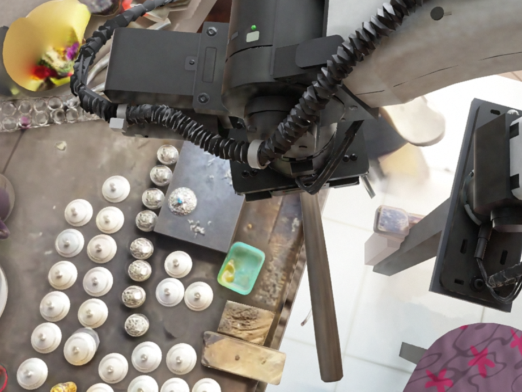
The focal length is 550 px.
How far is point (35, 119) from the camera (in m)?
0.57
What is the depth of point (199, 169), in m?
0.55
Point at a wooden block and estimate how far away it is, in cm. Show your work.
Position in the image: (234, 351)
Edge pixels: (237, 374), (254, 307)
Span in the image = sqrt((254 - 237)^2 + (374 - 307)^2) = 69 px
True span ≈ 6.4 cm
Depth = focal length * true span / span in the image = 550 * 6.4 / 69 = 51.0 cm
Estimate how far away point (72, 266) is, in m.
0.54
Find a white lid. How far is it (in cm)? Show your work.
Position in the image: (32, 370)
Edge pixels: (17, 373), (47, 373)
Span in the image = 47 - 17 = 30 px
True span ≈ 2.8 cm
Depth = focal length * true span / span in the image = 550 * 2.8 / 30 = 51.3 cm
